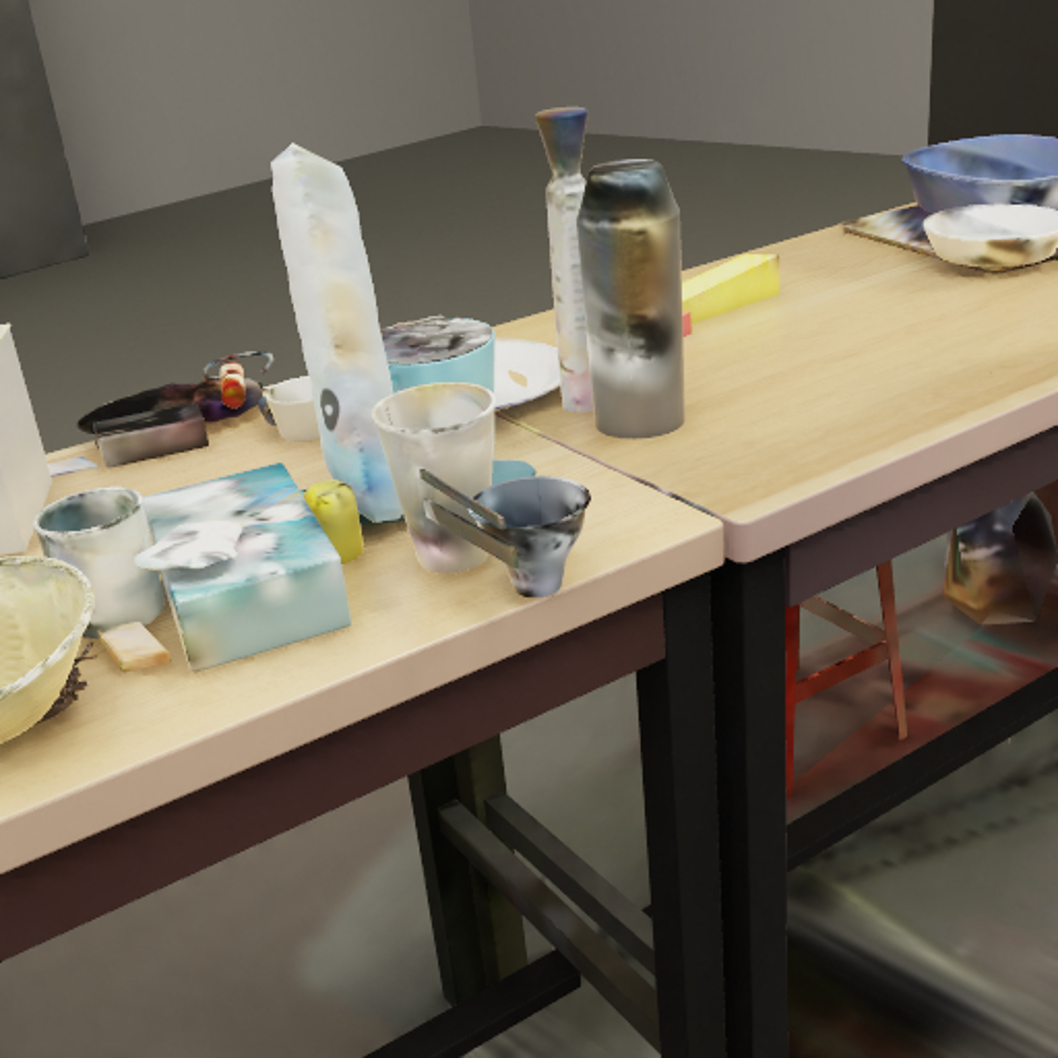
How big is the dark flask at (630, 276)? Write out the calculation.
Physical size ≈ 24.9 cm
Edge pixels: (625, 159), (638, 438)
Size in pixels = √((638 - 625)² + (438 - 159)²) = 279 px
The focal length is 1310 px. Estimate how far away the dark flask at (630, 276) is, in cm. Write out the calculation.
Distance = focal length · physical size / size in pixels = 1310 · 24.9 / 279 = 116.9 cm
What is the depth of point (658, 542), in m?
1.04
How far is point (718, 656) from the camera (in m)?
1.15
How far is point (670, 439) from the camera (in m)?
1.21
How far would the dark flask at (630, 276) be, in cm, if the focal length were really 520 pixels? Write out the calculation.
Distance = focal length · physical size / size in pixels = 520 · 24.9 / 279 = 46.4 cm
